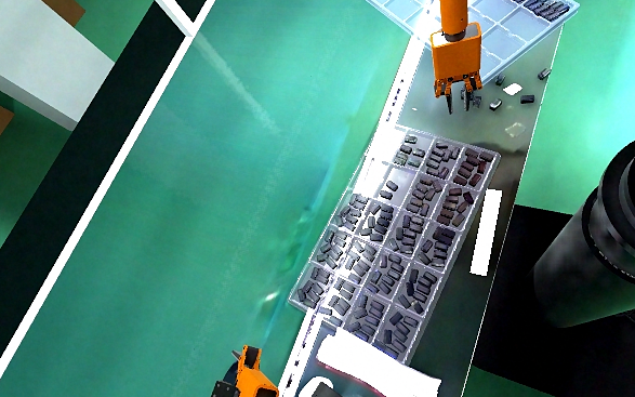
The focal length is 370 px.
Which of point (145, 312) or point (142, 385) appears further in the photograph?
point (145, 312)

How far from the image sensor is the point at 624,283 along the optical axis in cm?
43.9

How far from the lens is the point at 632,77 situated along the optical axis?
1.470 metres

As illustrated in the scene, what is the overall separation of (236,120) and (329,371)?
2.445ft

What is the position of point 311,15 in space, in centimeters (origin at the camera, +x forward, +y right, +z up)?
(118.4, -2.0, 58.1)

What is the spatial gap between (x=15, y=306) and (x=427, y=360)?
1223 millimetres

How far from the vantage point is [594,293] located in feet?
1.730

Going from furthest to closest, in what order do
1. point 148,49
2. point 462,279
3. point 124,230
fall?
point 148,49 → point 124,230 → point 462,279

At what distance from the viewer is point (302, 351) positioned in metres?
0.790

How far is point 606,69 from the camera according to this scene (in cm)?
151.8

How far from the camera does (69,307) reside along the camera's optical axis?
42.03 inches

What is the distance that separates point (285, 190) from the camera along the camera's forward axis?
96.4 cm

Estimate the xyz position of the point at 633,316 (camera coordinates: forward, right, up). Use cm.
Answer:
(86.8, 76.1, -28.4)

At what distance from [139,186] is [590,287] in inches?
45.36

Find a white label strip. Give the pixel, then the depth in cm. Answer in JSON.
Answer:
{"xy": [490, 212], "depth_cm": 76.6}

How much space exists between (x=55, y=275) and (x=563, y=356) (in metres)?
1.426

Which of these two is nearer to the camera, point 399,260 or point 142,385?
point 399,260

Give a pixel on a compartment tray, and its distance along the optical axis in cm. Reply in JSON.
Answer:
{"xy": [347, 279], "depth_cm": 80.3}

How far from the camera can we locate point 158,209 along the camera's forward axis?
1.094 meters
